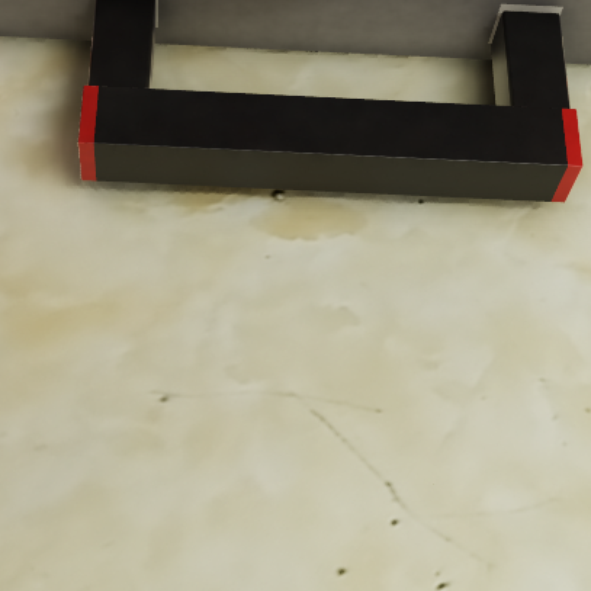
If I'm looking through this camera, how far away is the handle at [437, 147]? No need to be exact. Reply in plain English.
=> Approximately 35 centimetres.
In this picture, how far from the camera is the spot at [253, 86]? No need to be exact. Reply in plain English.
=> I'd estimate 39 centimetres.
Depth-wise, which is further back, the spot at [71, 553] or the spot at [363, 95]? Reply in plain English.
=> the spot at [363, 95]
